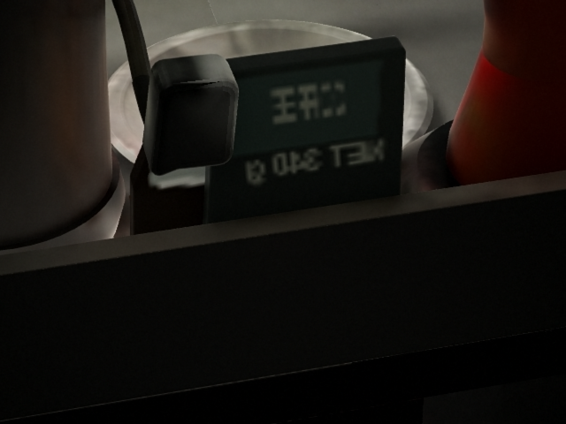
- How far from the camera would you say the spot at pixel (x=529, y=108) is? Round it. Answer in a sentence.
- The spot at pixel (x=529, y=108) lies at roughly 90 cm from the camera.
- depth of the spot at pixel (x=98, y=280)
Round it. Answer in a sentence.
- The picture puts the spot at pixel (x=98, y=280) at a depth of 82 cm.
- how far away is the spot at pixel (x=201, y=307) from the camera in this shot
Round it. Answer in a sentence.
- The spot at pixel (x=201, y=307) appears at a camera distance of 84 cm.
